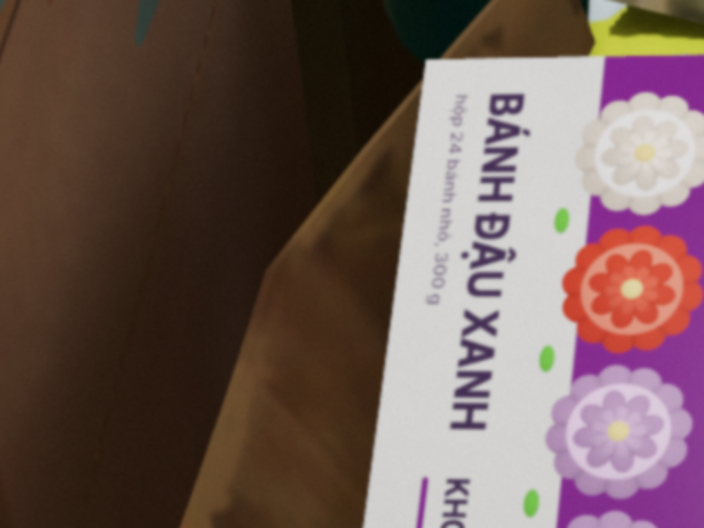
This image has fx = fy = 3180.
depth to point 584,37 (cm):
119.6
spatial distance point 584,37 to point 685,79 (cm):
11.7
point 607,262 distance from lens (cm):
105.7
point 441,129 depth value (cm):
109.8
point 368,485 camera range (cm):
108.0
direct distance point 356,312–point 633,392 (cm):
11.6
